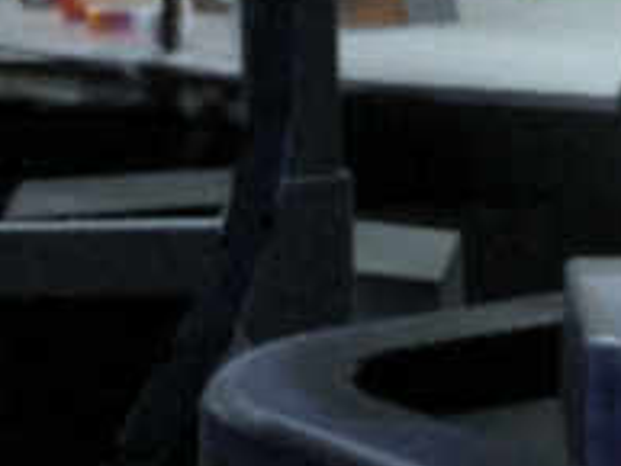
Measured in 3D, the distance from point 561,355 to point 133,461 is 314 millimeters.
From the viewpoint of this photo, point 291,441 is 919 millimeters away.
In this image, the depth of point 481,451 is roughly 896 millimeters.
Ranking point 281,457 and point 133,461 by depth, the farther comes out as point 281,457.
As the crow flies, point 291,441 to point 519,403 is 132 millimeters.
